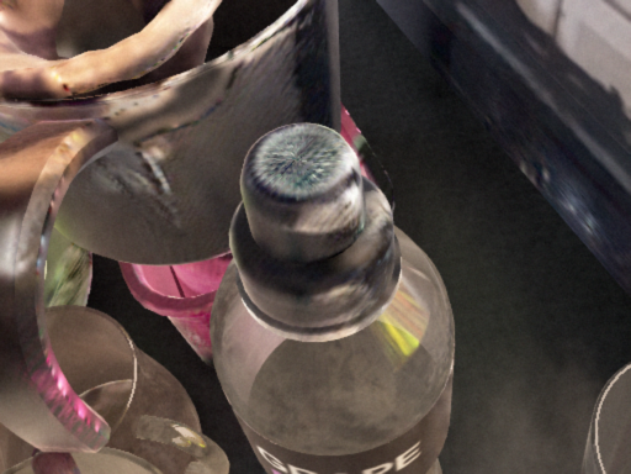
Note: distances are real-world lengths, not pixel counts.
Operator: Judging from the image, how far is the spot at pixel (498, 426) from the spot at pixel (178, 125)?
Robot: 223 millimeters
Operator: Looking at this photo, what's the depth of the spot at pixel (422, 178)?
Robot: 441 millimeters
Operator: What distance is the spot at pixel (279, 311) from the camera at?
Robot: 162 millimeters
Operator: i need the depth for the spot at pixel (498, 426)
Robot: 346 millimeters
Operator: How far away from the viewer does the spot at pixel (178, 125) sit?
Robot: 206 millimeters
Operator: How much depth separates the spot at pixel (137, 45) from the spot at pixel (552, 348)?
Robot: 173 millimeters
